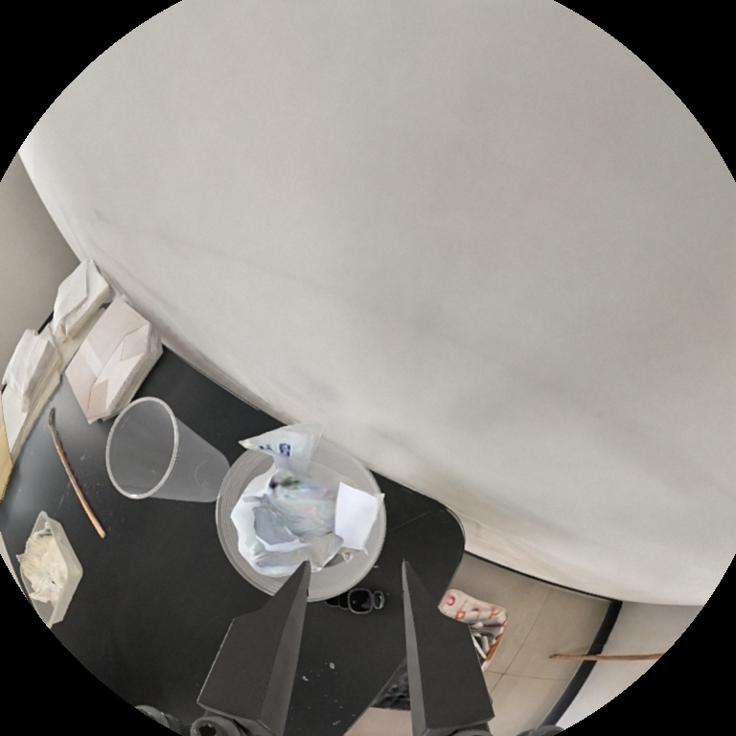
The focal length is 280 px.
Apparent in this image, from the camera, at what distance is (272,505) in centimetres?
13.8

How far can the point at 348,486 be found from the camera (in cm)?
14.0

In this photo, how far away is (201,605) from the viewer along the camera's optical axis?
0.18m

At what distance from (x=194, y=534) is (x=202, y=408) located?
0.485ft

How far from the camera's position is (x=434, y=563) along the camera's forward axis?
0.719ft

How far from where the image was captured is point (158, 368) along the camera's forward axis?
328 millimetres

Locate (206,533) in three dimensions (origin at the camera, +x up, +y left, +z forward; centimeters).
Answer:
(-17.2, 16.8, 22.7)

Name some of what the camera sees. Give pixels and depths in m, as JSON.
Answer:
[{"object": "empty clear plastic cup", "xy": [180, 462], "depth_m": 0.172}, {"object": "folded white paper bag", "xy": [102, 389], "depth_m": 0.278}]

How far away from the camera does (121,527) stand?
214 millimetres

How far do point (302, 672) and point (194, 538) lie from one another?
179mm

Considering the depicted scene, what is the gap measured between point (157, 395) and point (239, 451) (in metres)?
0.16

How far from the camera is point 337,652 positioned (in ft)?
0.56

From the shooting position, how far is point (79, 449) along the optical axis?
257mm

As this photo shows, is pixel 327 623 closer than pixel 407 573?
No

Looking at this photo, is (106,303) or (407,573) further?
(106,303)

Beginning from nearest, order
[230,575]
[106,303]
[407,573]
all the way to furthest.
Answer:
[407,573] → [230,575] → [106,303]

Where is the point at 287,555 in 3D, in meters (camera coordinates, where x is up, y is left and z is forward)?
(-0.103, 0.044, 0.128)

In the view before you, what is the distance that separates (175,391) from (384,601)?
0.34 m
